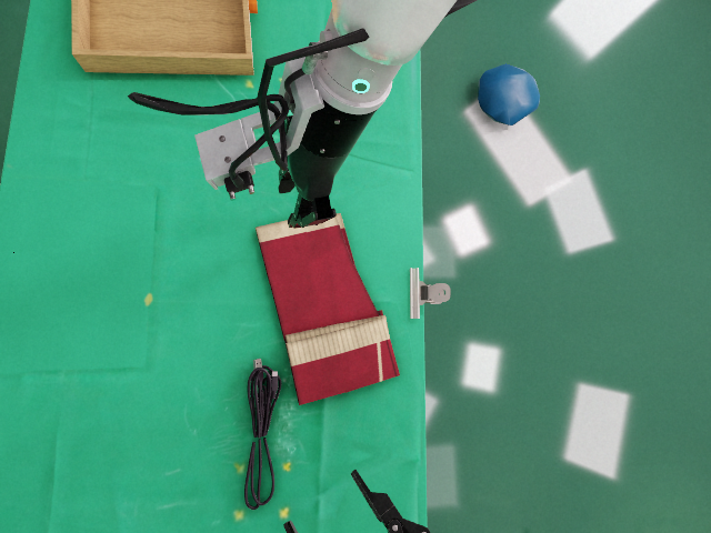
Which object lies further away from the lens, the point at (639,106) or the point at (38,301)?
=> The point at (639,106)
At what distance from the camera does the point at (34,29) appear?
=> About 22.8 in
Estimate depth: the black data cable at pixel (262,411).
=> About 21.4 in
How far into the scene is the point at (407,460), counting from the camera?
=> About 22.9 in
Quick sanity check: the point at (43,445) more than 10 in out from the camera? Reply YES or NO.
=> YES
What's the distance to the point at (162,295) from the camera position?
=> About 21.9 in
